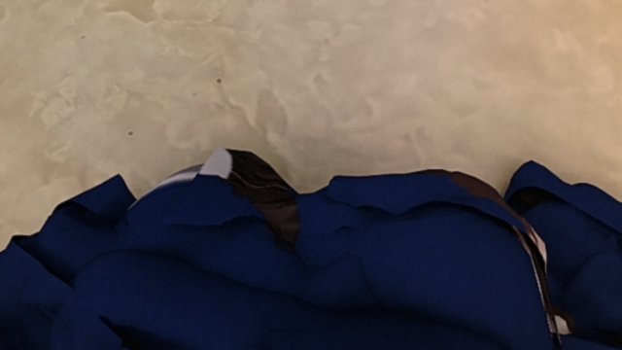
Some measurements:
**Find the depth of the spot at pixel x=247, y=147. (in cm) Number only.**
19.1

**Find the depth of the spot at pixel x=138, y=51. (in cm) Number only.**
21.0

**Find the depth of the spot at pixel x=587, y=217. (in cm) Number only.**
13.8

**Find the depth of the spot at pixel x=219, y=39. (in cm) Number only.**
21.0

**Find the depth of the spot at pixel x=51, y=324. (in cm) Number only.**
12.0

